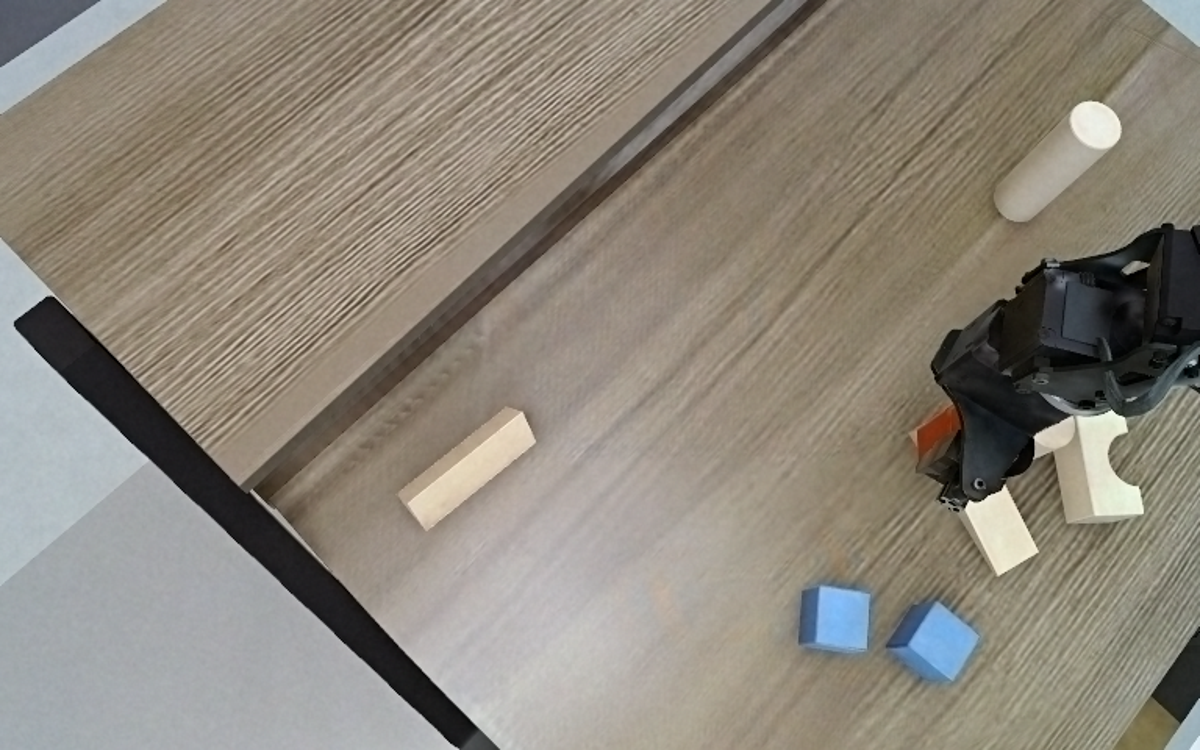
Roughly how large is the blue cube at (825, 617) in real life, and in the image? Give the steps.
Real size ≈ 3.7 cm
Edges: (800, 616), (870, 621)
Size in the image = √((870 - 800)² + (621 - 616)²) = 70 px
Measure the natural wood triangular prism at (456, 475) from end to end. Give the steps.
Real size ≈ 7.6 cm
Edges: (411, 512), (526, 420)
Size in the image = √((526 - 411)² + (512 - 420)²) = 147 px
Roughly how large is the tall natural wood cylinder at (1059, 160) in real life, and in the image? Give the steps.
Real size ≈ 9.1 cm
Edges: (1004, 216), (1111, 109)
Size in the image = √((1111 - 1004)² + (216 - 109)²) = 151 px
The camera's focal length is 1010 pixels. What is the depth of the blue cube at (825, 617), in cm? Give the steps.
Depth = focal length × real size / size in the image = 1010 × 3.7 / 70 = 53.4 cm
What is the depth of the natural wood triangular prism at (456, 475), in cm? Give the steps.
Depth = focal length × real size / size in the image = 1010 × 7.6 / 147 = 52.2 cm
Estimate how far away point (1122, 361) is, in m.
0.326
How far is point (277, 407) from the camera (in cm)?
40.4
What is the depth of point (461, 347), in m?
0.558
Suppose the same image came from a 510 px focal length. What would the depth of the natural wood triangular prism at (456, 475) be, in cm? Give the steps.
Depth = focal length × real size / size in the image = 510 × 7.6 / 147 = 26.4 cm
